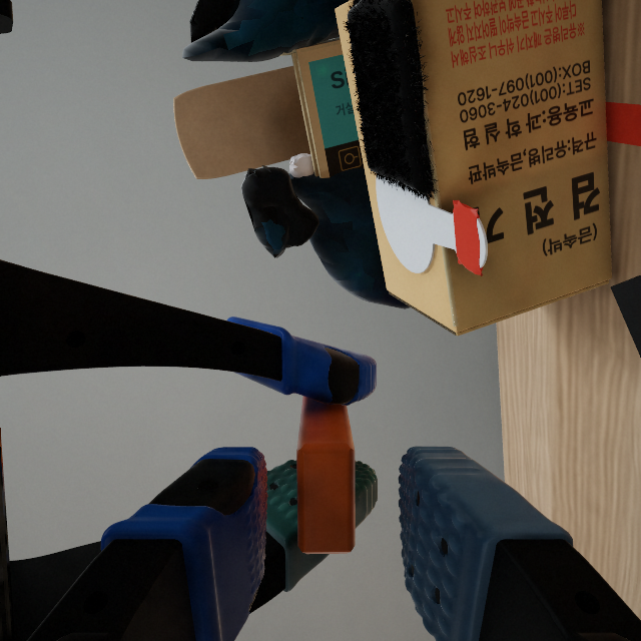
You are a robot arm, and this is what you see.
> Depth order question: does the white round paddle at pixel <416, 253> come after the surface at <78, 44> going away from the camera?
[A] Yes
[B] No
B
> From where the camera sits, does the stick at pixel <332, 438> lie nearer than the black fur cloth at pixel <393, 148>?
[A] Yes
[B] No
A
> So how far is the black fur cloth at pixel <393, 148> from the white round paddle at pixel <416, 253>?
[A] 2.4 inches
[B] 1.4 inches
A
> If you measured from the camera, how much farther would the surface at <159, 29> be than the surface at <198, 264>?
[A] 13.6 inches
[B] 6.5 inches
B
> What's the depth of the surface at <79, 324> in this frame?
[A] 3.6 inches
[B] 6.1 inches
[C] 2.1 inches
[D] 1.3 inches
A
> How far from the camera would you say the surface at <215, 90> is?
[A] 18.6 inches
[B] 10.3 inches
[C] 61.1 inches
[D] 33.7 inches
A
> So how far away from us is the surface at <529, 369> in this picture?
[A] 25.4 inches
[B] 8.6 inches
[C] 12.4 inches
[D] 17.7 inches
D
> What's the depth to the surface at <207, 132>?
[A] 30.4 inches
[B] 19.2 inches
B
